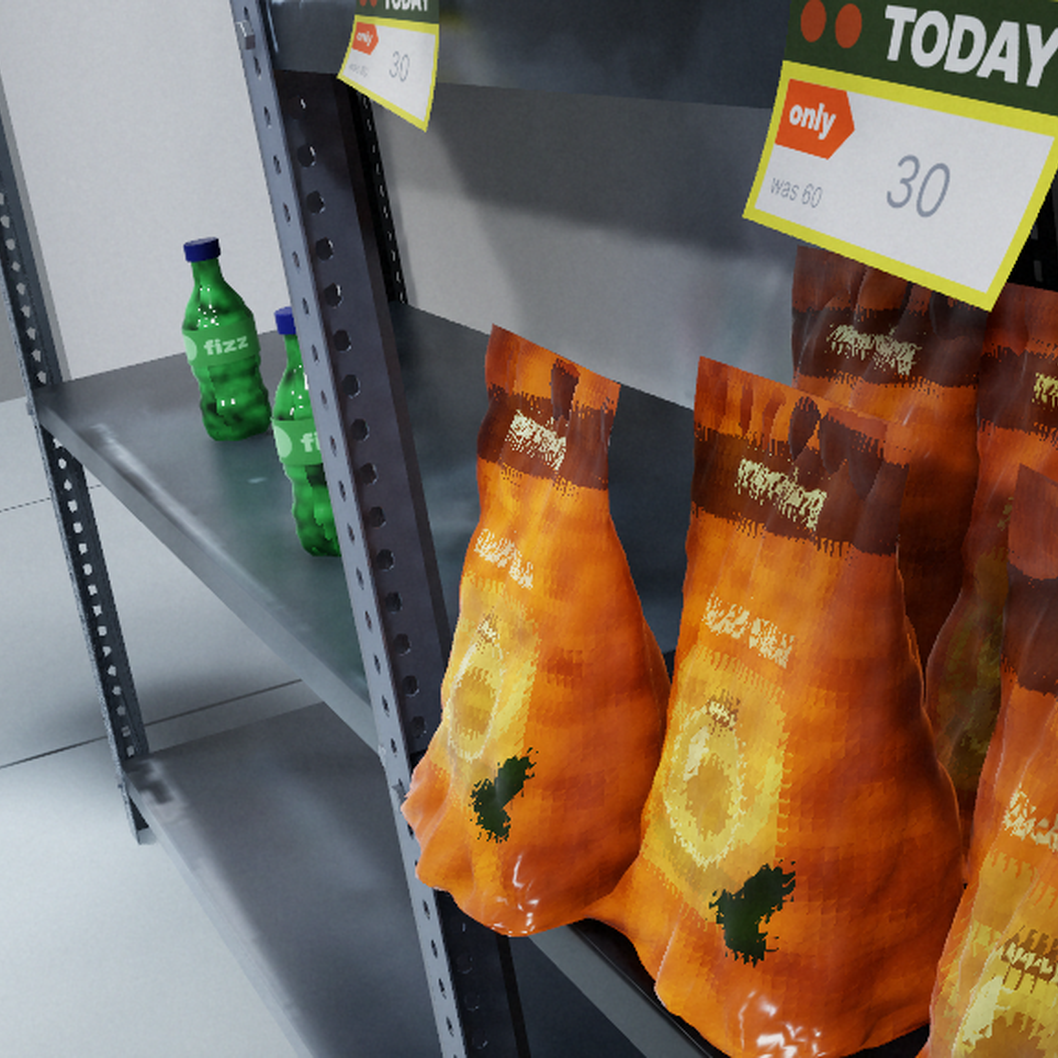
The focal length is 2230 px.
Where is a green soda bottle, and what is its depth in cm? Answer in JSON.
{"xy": [226, 412], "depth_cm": 180.5}
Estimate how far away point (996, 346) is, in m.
0.916
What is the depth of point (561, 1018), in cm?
163.2
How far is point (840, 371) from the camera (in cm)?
101.9
